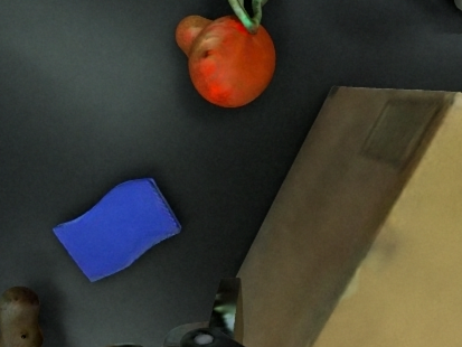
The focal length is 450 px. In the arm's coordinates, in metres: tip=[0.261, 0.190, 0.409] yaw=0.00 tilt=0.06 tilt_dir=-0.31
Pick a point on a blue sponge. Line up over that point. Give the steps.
Blue sponge: at (119, 217)
Going straight down, the gripper lands at: (274, 152)
Gap right in the picture ≈ -0.162 m
Gap up in the picture ≈ -0.057 m
Picture right, in the arm's axes = (cos(yaw), sin(yaw)) = (cos(0.00), sin(0.00)) = (1.000, 0.000)
Picture up, in the arm's axes = (-sin(yaw), cos(yaw)) = (0.000, 1.000)
Move = gap right * picture right + gap up * picture up = -0.162 * (1.000, 0.000) + (-0.057) * (0.000, 1.000) = (-0.162, -0.057) m
Goal = tip + move = (0.261, 0.190) + (-0.162, -0.057) = (0.099, 0.133) m
Distance to move = sqrt((-0.162)^2 + (-0.057)^2) = 0.172 m
Lined up already (within 0.02 m)? 0.172 >= 0.02, so no
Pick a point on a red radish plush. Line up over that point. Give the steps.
Red radish plush: at (231, 45)
Going straight down, the gripper lands at: (274, 152)
Gap right in the picture ≈ -0.041 m
Gap up in the picture ≈ 0.102 m
Picture right, in the arm's axes = (cos(yaw), sin(yaw)) = (cos(0.00), sin(0.00)) = (1.000, 0.000)
Picture up, in the arm's axes = (-sin(yaw), cos(yaw)) = (0.000, 1.000)
Move = gap right * picture right + gap up * picture up = -0.041 * (1.000, 0.000) + 0.102 * (0.000, 1.000) = (-0.041, 0.102) m
Goal = tip + move = (0.261, 0.190) + (-0.041, 0.102) = (0.220, 0.292) m
Distance to move = sqrt((-0.041)^2 + 0.102^2) = 0.110 m
Lined up already (within 0.02 m)? 0.110 >= 0.02, so no
